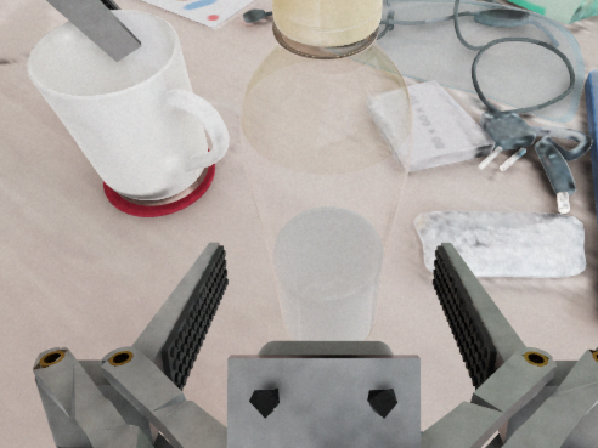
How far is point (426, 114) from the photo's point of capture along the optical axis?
38.3 centimetres

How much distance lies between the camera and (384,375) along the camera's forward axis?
2.46 inches

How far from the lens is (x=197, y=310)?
161 millimetres

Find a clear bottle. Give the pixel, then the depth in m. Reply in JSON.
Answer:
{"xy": [334, 166], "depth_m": 0.134}

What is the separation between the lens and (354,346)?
0.248 ft

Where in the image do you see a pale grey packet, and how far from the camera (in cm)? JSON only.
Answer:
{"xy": [495, 237], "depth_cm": 31.0}

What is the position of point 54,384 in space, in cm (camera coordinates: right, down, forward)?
(-6.0, 4.0, 11.7)

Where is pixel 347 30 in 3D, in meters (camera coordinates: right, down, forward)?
(0.012, -0.049, 0.113)

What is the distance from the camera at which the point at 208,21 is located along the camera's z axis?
19.98 inches

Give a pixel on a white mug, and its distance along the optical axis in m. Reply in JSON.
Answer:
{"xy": [158, 126], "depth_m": 0.287}

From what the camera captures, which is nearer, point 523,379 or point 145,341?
point 523,379

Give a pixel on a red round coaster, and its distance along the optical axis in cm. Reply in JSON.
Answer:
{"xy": [178, 205], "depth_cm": 35.0}

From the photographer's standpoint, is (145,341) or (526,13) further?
(526,13)

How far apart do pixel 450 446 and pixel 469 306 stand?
65 mm

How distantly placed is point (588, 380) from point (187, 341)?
0.384 feet

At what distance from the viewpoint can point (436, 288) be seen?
19.1cm

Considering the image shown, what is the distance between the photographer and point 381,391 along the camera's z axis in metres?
0.061

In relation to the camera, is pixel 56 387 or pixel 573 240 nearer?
pixel 56 387

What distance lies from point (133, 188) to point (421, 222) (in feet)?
0.680

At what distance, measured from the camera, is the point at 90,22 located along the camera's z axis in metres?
0.292

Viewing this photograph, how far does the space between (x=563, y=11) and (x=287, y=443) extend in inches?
22.44
